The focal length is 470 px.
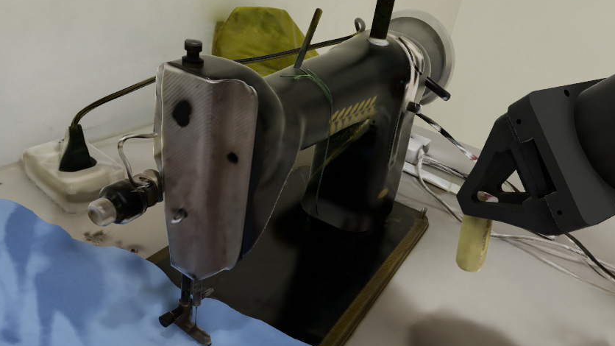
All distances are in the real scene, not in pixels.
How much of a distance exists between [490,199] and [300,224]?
0.755ft

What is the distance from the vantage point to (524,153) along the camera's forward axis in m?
0.23

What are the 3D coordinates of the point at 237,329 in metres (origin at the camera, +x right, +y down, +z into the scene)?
(-0.051, 0.115, 0.352)

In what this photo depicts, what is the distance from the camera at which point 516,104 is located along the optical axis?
0.692 feet

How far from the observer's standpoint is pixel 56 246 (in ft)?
1.22

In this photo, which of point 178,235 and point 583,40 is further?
point 583,40

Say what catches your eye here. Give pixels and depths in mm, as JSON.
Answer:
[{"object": "black sewing machine", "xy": [343, 244], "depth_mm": 467}, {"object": "electrical connector", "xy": [76, 168], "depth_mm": 473}, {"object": "cord", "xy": [101, 102], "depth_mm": 439}]

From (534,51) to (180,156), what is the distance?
1.60 meters

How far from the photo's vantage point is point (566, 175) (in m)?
0.20

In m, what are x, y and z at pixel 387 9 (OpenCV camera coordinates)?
(0.069, -0.138, 0.406)

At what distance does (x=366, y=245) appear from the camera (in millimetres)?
472

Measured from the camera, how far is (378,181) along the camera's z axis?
47.5cm

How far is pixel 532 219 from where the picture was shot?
0.24 meters

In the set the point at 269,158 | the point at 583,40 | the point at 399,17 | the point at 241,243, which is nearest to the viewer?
the point at 269,158

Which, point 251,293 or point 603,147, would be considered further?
point 251,293

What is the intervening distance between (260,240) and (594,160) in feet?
1.03

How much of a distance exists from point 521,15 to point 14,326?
1.67m

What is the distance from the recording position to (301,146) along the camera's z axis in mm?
326
